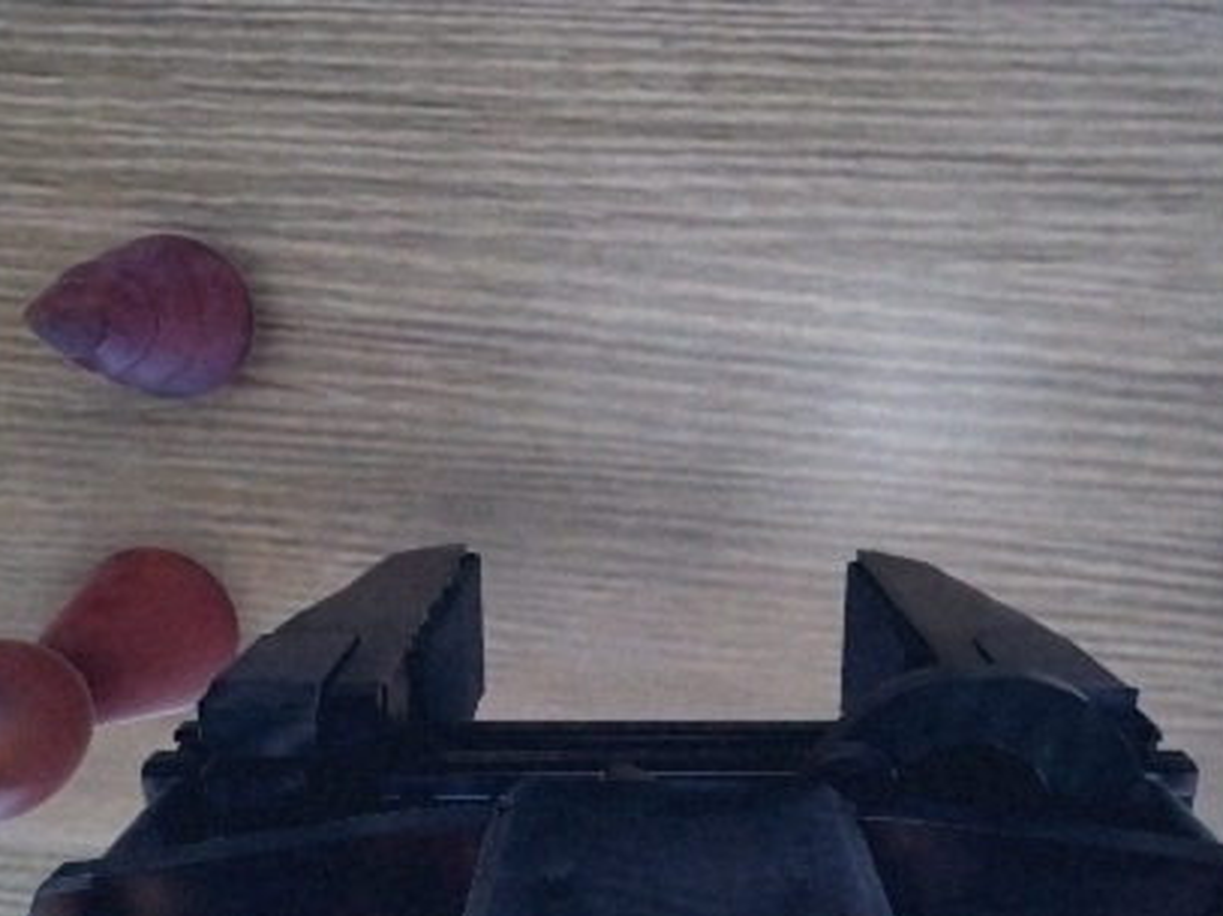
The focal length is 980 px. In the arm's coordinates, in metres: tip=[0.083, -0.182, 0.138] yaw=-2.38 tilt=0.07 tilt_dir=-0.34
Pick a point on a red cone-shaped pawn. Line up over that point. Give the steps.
Red cone-shaped pawn: at (160, 650)
Where the gripper would land: (666, 517)
Offset right in the picture ≈ -0.103 m
Offset up in the picture ≈ -0.024 m
Picture right, in the arm's axes = (cos(yaw), sin(yaw)) = (cos(-2.38), sin(-2.38)) = (-0.724, -0.690)
Picture up, in the arm's axes = (-sin(yaw), cos(yaw)) = (0.690, -0.724)
Move = offset right × picture right + offset up × picture up = -0.103 × (-0.724, -0.690) + (-0.024) × (0.690, -0.724) = (0.058, 0.088) m
Target = tip + move = (0.083, -0.182) + (0.058, 0.088) = (0.141, -0.094) m
Distance to move = √(0.058² + 0.088²) = 0.105 m
Already lined up (within 0.02 m)? 0.105 ≥ 0.02, so no
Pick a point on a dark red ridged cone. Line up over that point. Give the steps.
Dark red ridged cone: at (148, 298)
Where the gripper would land: (666, 517)
Offset right in the picture ≈ -0.095 m
Offset up in the picture ≈ 0.047 m
Picture right, in the arm's axes = (cos(yaw), sin(yaw)) = (cos(-2.38), sin(-2.38)) = (-0.724, -0.690)
Picture up, in the arm's axes = (-sin(yaw), cos(yaw)) = (0.690, -0.724)
Move = offset right × picture right + offset up × picture up = -0.095 × (-0.724, -0.690) + 0.047 × (0.690, -0.724) = (0.101, 0.032) m
Target = tip + move = (0.083, -0.182) + (0.101, 0.032) = (0.184, -0.150) m
Distance to move = √(0.101² + 0.032²) = 0.106 m
Already lined up (within 0.02 m)? 0.106 ≥ 0.02, so no
